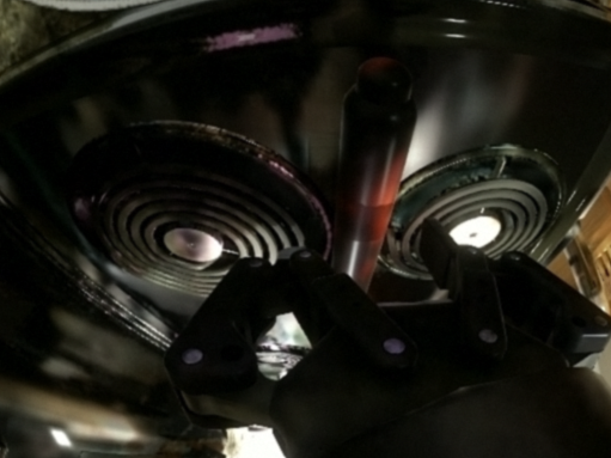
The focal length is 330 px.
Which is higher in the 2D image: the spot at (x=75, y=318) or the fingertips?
the fingertips
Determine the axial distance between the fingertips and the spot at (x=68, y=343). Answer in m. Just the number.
0.053
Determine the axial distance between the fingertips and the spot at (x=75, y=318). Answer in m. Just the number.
0.079
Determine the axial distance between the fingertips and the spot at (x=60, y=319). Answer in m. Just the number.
0.058
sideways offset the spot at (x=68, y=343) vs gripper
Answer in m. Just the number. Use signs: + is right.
-0.311
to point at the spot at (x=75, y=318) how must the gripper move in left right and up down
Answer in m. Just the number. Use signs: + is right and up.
-0.309, -0.146
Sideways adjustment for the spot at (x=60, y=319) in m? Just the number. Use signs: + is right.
-0.312
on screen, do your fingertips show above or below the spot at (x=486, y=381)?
above
